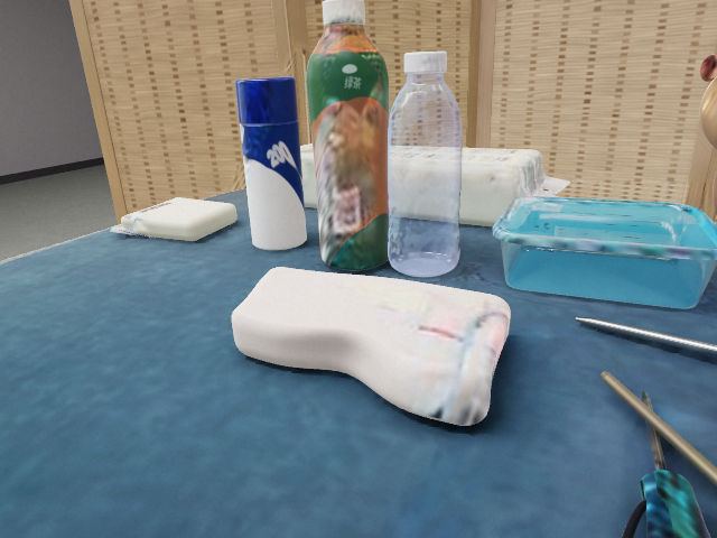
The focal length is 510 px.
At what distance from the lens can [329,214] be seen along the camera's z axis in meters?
0.404

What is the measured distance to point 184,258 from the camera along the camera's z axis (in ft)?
1.521

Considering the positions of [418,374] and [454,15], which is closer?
[418,374]

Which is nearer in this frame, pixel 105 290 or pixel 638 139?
pixel 105 290

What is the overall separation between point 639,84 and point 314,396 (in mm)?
1114

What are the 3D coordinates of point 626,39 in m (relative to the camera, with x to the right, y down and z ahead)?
(0.558, -0.477, 1.056)

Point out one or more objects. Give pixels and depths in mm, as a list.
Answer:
- blue capped bottle (279, 228): 464 mm
- clear blue plastic food box (579, 267): 341 mm
- clear water bottle (428, 179): 367 mm

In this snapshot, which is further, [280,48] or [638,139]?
[638,139]

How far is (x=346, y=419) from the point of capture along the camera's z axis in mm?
241

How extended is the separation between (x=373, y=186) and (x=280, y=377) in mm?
179

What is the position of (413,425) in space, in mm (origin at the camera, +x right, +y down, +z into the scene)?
(26, 73, 236)

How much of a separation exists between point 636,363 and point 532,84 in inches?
41.47

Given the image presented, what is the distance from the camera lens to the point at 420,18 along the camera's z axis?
108.7 cm

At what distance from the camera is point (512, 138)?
48.94 inches

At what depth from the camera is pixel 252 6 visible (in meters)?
0.935

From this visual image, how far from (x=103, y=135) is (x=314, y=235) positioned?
895 millimetres

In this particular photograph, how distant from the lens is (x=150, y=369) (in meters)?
0.290

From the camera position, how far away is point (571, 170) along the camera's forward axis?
1.197 meters
